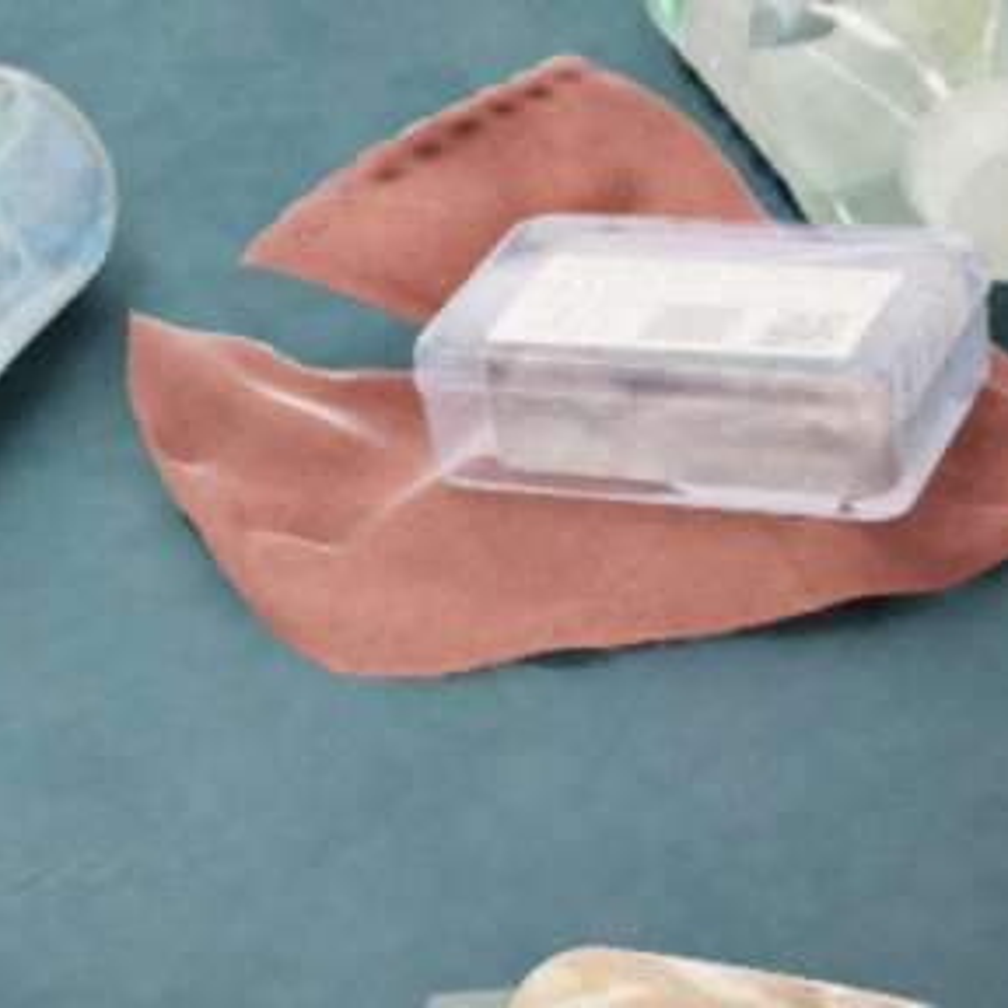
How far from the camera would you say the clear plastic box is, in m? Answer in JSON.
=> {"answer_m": 0.574}
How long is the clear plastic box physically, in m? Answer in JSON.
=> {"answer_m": 0.101}
